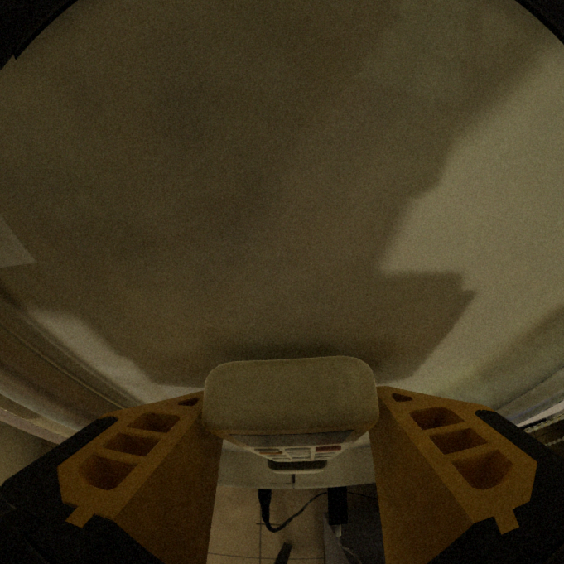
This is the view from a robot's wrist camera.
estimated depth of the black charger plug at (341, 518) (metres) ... 0.266
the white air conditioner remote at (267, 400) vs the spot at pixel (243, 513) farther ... spot at pixel (243, 513)
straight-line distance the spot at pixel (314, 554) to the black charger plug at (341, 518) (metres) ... 1.284
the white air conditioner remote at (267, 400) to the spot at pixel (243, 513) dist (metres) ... 1.588
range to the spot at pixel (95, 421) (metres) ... 0.061
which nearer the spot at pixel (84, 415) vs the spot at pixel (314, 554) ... spot at pixel (84, 415)
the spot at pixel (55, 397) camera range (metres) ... 0.088
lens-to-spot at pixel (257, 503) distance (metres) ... 1.215
